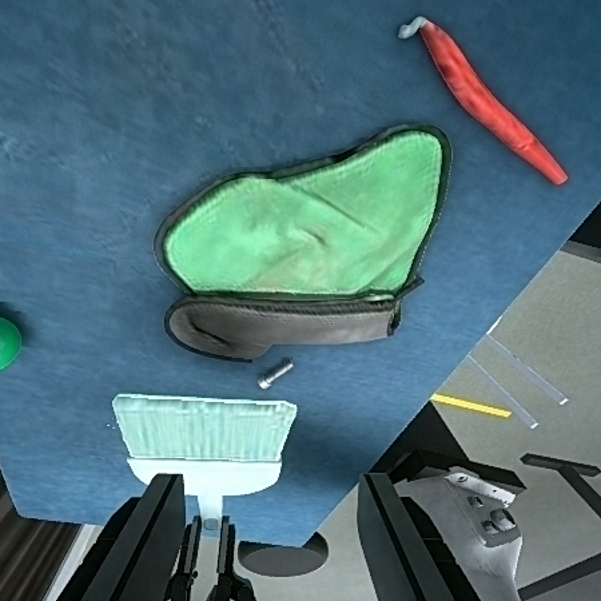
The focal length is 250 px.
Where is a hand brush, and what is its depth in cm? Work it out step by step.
Pixel: (158, 425)
Endpoints: (127, 459), (280, 467)
Apparent size = sqrt((280 - 127)^2 + (467 - 459)^2) = 153 px
Real size: about 11.7 cm
Distance from the camera = focal length * real size / apparent size = 250 * 11.7 / 153 = 19.1 cm
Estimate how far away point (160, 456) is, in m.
0.19
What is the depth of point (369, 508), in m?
0.07
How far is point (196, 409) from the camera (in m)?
0.17
